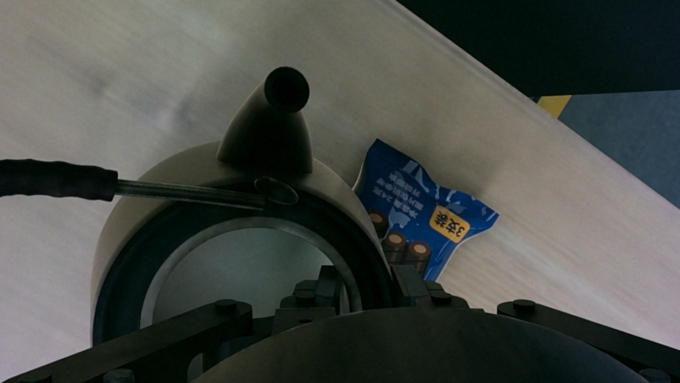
How far back from the lens is the spot at pixel (133, 320)?

That's 16.3 cm.

What's the depth of the spot at pixel (328, 298) in this frame?

It's roughly 15.3 cm from the lens.

Could you estimate how far the spot at pixel (59, 7) is from the camera?

24.9 cm or so.

Let me know how far beyond the spot at pixel (295, 289) the spot at pixel (582, 316) sits along the viewing direction.

13.3 cm, approximately.

Can you tell how far the spot at pixel (449, 164) is from the camera?

Its depth is about 29.0 cm.

Work out how far the spot at pixel (477, 226) is from the camera's viewpoint.

Looks like 26.9 cm.

